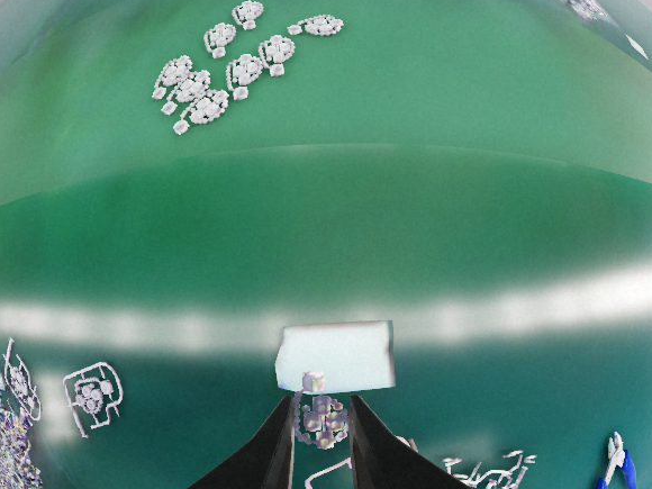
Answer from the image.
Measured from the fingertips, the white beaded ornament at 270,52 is 18 cm away.
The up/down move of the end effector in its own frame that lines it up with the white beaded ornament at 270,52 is 15 cm up.
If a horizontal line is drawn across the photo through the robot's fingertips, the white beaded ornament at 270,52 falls above it.
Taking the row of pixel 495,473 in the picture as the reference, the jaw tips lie above it.
